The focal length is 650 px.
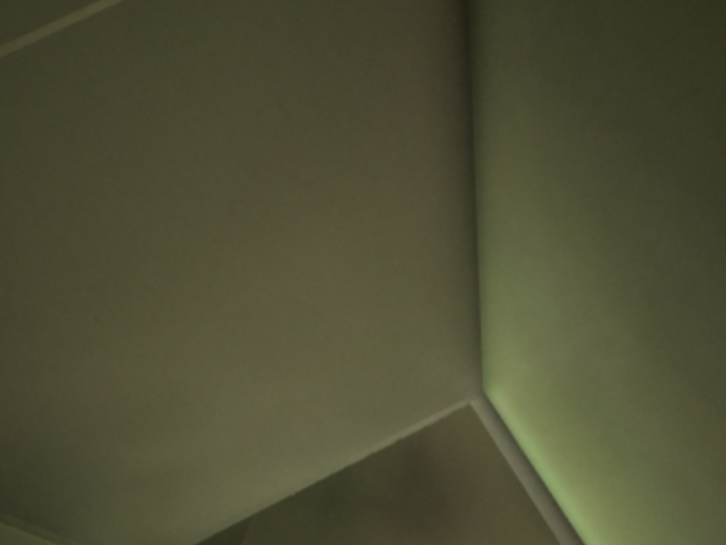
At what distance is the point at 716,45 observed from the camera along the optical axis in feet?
0.448

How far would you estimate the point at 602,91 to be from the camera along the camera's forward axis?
17.9 cm

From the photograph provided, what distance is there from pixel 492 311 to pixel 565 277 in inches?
4.45

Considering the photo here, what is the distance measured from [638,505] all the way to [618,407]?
0.200 feet

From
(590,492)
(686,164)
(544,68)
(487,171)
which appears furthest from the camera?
(590,492)

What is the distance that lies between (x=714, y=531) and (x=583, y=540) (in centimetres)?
19.3

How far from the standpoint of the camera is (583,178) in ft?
0.682

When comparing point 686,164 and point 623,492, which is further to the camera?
point 623,492

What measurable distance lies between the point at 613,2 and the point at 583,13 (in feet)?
0.042

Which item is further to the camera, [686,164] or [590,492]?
[590,492]

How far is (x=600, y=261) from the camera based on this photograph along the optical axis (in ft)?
0.724

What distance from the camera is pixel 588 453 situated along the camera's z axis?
0.320 metres

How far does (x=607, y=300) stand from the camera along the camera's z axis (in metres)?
0.228

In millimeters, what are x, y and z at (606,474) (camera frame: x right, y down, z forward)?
(118, 98, 309)

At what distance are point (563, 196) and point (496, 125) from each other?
0.140 ft

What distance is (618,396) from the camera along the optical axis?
0.838 ft

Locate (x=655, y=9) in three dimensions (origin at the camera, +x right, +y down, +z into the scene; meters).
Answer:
(0.063, -0.056, 0.148)

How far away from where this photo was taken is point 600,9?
165mm

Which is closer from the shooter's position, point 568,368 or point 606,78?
point 606,78

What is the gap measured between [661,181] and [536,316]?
0.137 m

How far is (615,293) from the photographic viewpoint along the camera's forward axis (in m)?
0.221

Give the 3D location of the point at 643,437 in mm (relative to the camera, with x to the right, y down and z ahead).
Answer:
(110, 64, 250)

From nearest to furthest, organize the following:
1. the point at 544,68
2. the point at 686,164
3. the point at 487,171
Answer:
the point at 686,164 < the point at 544,68 < the point at 487,171
